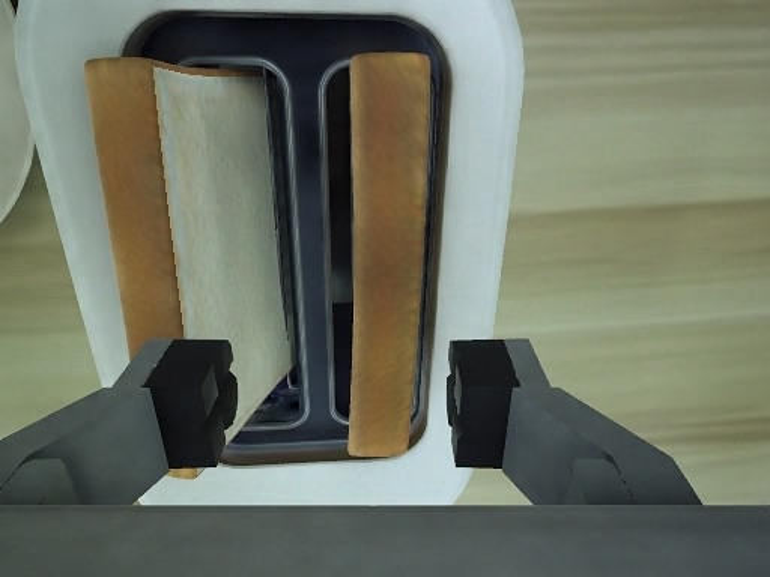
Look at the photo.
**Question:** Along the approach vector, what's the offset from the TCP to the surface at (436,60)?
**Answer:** 0.074 m

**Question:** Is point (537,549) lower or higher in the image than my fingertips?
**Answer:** Lower

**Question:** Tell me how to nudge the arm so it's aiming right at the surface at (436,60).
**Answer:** 0.023 m to the right and 0.051 m up

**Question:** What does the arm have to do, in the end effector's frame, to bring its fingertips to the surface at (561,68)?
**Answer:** 0.105 m to the right, 0.037 m up and 0.228 m forward

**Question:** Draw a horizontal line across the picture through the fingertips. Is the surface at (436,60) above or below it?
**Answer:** Above

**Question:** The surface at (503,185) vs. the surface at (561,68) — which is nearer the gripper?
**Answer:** The surface at (503,185)

